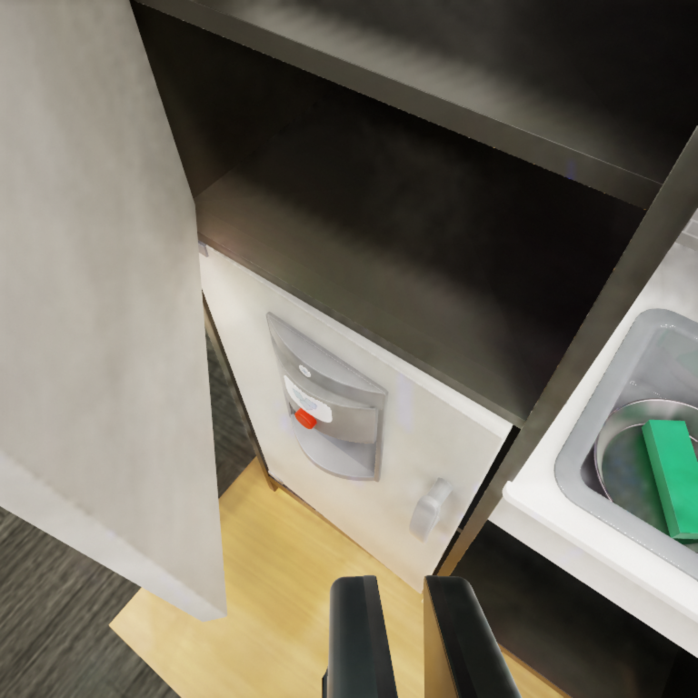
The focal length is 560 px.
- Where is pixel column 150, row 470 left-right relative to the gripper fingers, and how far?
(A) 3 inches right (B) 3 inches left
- B
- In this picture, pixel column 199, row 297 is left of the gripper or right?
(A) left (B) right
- A
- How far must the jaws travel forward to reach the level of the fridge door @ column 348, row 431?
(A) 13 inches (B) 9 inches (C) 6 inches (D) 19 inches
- A
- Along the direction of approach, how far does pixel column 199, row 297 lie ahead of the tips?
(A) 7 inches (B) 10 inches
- B
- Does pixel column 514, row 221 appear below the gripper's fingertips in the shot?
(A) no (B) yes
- A
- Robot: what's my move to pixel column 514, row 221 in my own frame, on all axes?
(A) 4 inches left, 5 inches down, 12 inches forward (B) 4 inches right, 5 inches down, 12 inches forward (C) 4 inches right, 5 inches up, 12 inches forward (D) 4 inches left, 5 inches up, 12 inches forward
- C
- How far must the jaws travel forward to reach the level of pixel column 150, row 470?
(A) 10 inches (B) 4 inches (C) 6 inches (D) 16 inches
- B
